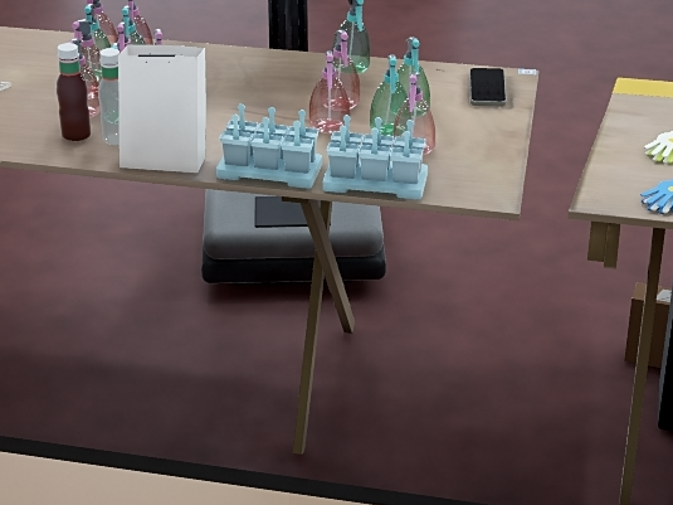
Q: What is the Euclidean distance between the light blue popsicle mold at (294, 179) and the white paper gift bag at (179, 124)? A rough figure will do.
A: 0.3 m
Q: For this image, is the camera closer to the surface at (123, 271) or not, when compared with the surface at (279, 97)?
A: no
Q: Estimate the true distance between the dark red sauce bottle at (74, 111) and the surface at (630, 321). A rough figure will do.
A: 1.5 m
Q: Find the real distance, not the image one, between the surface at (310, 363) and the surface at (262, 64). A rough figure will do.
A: 0.7 m
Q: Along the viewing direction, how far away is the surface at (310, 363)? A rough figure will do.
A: 3.6 m
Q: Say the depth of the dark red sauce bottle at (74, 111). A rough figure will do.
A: 3.2 m
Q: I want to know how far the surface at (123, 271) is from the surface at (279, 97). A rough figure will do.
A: 1.0 m
